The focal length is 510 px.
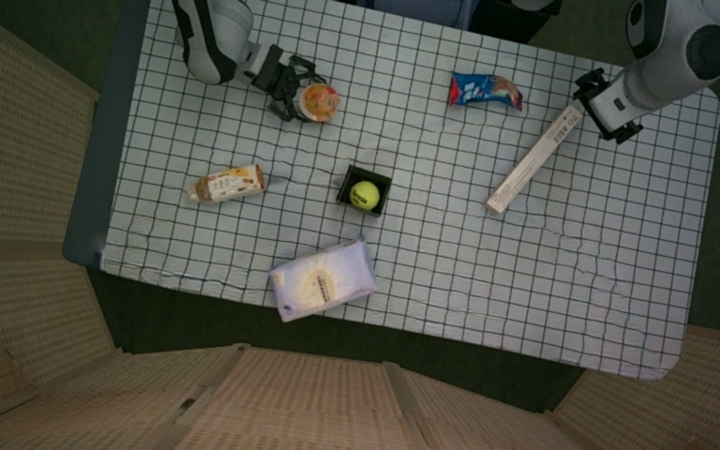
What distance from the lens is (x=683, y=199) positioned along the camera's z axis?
1.27 meters

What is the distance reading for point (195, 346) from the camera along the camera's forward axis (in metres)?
1.89

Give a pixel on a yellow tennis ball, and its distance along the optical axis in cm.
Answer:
[363,192], 116.1 cm

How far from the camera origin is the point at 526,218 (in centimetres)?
124.8

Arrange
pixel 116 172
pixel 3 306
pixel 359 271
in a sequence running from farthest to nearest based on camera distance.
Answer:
pixel 3 306
pixel 116 172
pixel 359 271

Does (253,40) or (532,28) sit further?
(532,28)

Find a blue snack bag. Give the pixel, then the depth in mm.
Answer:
(477,84), 1205 mm

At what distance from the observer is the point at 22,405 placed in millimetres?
1233

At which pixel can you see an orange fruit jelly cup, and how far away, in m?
[321,101], 1.185 m

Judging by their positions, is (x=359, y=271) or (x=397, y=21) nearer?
(x=359, y=271)

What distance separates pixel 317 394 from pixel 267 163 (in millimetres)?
621

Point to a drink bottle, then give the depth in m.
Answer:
(207,193), 1.153 m

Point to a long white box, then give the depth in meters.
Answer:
[563,121], 1.225 meters

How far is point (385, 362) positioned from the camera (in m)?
1.91

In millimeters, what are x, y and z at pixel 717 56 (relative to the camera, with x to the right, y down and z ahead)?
(483, -227, 694)

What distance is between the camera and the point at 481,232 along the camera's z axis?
1.24 metres

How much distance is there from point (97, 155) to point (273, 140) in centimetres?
41.2

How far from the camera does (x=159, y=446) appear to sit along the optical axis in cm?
88.7

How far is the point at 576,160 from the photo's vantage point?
1263mm

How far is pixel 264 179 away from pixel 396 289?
406 millimetres

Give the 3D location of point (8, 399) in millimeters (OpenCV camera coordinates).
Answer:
(-821, 409, 1202)

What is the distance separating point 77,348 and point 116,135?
771mm
